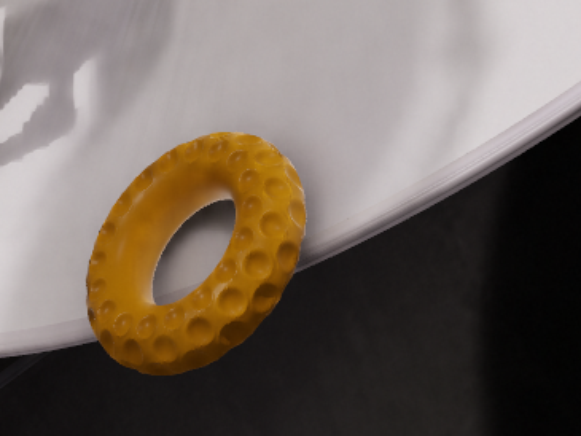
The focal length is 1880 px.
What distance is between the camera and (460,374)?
6.638ft

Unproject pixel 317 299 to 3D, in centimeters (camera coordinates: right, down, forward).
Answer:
(3.2, 9.7, 222.7)

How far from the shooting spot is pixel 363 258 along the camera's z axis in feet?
7.265

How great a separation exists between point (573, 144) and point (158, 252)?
1.504 metres

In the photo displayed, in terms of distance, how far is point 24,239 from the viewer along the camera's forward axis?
2.314ft

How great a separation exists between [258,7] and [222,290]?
0.143 m

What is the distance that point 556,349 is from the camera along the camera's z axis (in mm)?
1959

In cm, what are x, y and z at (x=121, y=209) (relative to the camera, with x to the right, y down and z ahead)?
(-5.8, -0.3, 64.2)

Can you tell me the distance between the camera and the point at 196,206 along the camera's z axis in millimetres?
639

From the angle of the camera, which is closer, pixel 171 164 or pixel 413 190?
pixel 413 190

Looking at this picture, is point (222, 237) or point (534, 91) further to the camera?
point (222, 237)

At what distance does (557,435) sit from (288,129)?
131.1 centimetres

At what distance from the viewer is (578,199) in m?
2.051

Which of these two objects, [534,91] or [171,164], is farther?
[171,164]

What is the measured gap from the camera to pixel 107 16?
75.1 centimetres

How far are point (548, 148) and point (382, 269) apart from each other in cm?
23.7

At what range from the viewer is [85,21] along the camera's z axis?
0.760m
